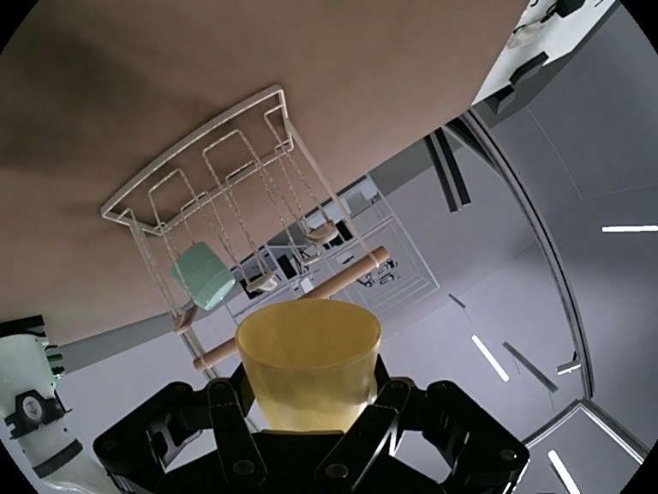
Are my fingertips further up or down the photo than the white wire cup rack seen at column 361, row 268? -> down
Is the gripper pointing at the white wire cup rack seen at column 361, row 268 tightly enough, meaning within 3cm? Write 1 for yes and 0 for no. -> 0
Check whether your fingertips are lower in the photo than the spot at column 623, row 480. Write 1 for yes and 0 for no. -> 0
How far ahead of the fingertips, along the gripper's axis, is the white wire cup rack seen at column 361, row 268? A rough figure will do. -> about 10cm
